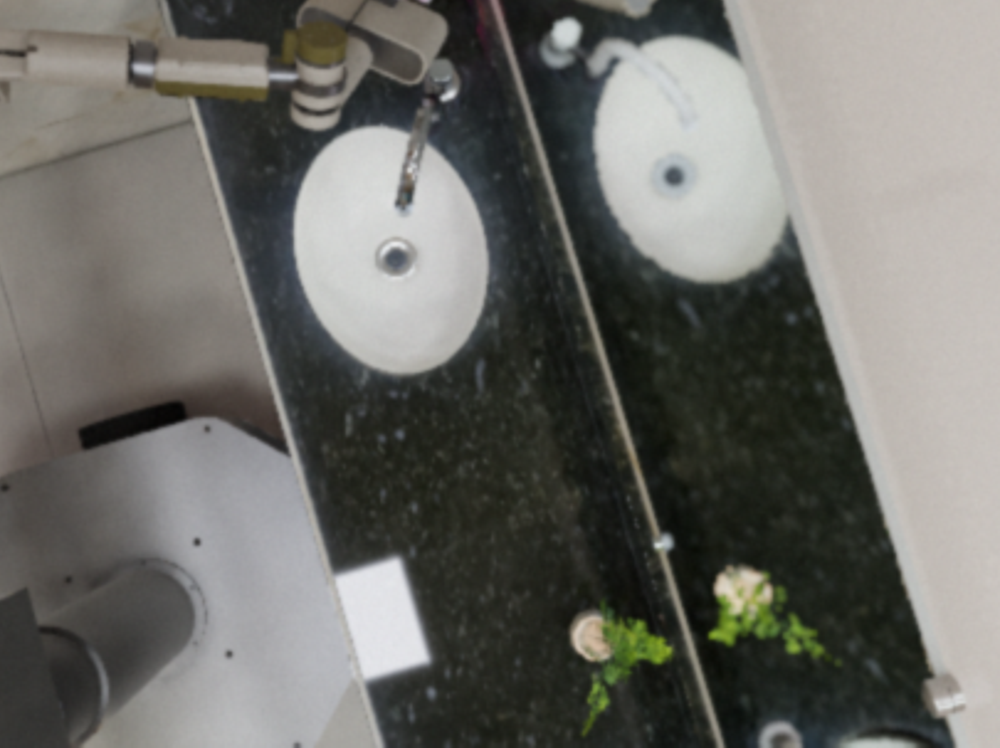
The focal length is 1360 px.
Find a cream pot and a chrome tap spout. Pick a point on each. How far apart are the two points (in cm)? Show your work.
Cream pot: pixel (586, 630), depth ≈ 170.2 cm
Chrome tap spout: pixel (420, 132), depth ≈ 155.4 cm
Difference across the image ≈ 63.7 cm
Depth difference = 170.2 − 155.4 = 14.8 cm
Straight-line distance = √(difference across the image² + depth difference²) = √(63.7² + 14.8²) = 65.4 cm
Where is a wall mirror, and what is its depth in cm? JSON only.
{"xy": [635, 122], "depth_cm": 102.9}
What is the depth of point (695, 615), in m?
1.486
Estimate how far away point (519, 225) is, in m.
1.765
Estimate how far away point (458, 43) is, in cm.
177.8
